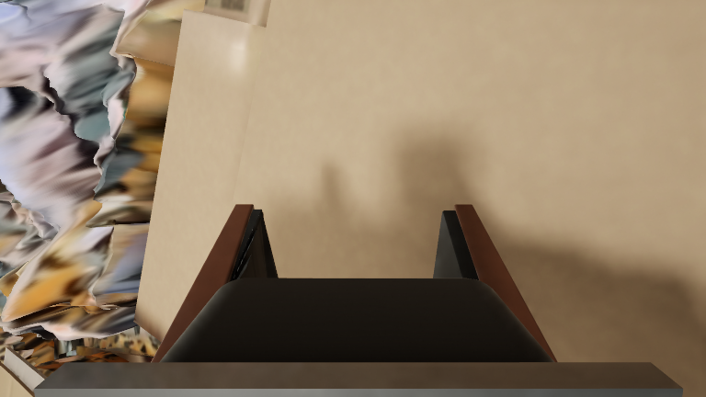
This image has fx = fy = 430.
How far back from the lens is the spot at pixel (605, 127)?
[A] 21 cm [B] 7 cm [C] 12 cm
Answer: C
The spot at pixel (309, 164) and the spot at pixel (383, 200): distance?
[A] 2 cm [B] 17 cm [C] 4 cm [D] 8 cm
Answer: C
quick q: the spot at pixel (40, 60) under 15 cm from the cam?
[A] Yes [B] No
Answer: B
Between the spot at pixel (309, 164) and the spot at pixel (5, 117), which is nearer the lens?
[A] the spot at pixel (309, 164) [B] the spot at pixel (5, 117)
Answer: A
dist the spot at pixel (5, 117) to the spot at pixel (425, 183)?
[A] 83 cm [B] 144 cm [C] 48 cm [D] 27 cm
Answer: D
How far off is the spot at pixel (383, 200) from whoever took this picture?
[A] 17 cm [B] 35 cm
Answer: A
